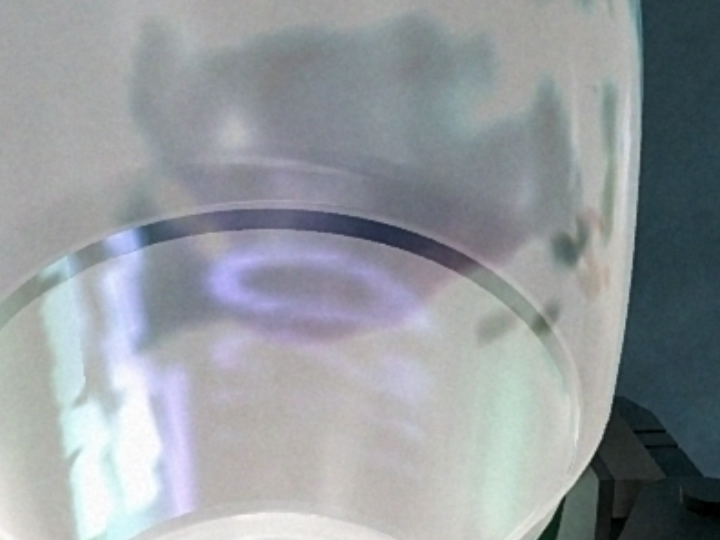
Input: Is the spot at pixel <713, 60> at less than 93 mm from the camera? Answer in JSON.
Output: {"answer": false}
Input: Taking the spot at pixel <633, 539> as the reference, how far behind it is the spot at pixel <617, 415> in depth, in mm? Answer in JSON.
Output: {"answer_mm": 29}
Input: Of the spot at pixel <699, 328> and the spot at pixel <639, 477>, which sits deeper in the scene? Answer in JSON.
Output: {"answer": "spot at pixel <699, 328>"}
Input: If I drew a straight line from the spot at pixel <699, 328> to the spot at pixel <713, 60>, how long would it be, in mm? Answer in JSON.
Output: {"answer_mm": 45}
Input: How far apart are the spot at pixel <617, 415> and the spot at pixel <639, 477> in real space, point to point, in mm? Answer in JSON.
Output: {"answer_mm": 15}
